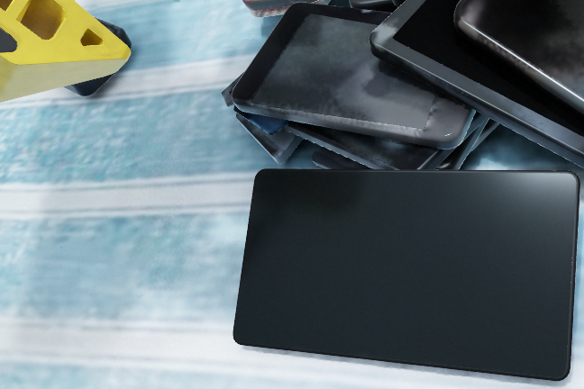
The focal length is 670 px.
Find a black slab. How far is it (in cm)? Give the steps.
Location: (387, 253)
Edge pixels: (243, 258), (575, 276)
Size in pixels = √((575 − 243)² + (276 − 258)²) = 332 px
True size ≈ 12.9 cm
Depth = focal length × true size ÷ size in pixels = 670 × 12.9 ÷ 332 = 26.0 cm
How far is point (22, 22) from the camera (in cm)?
18.8
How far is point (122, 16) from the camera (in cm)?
41.7
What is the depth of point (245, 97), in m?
0.30
